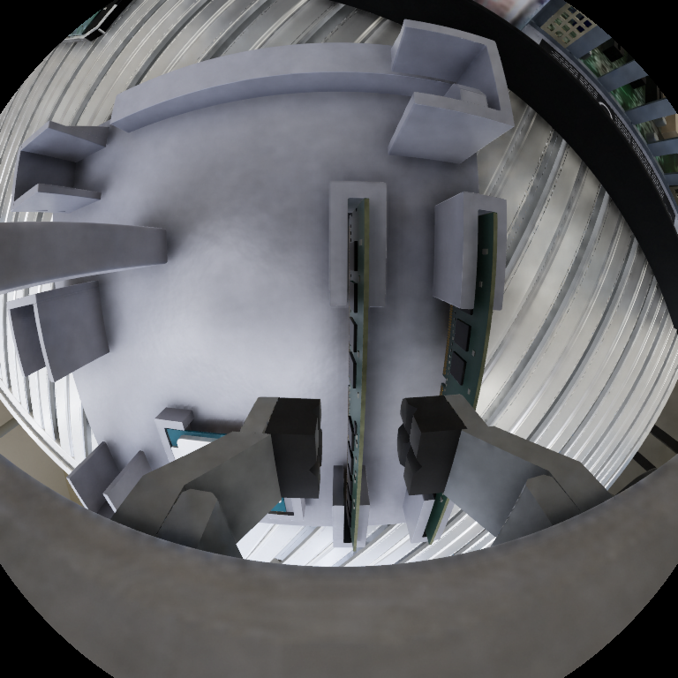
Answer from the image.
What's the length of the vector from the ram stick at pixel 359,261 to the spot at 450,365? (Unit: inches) 2.0
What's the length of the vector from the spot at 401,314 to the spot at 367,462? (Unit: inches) 2.7
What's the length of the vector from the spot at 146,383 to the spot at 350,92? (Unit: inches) 6.0
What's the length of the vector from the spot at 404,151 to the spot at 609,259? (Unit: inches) 5.0
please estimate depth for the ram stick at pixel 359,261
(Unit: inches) 2.9
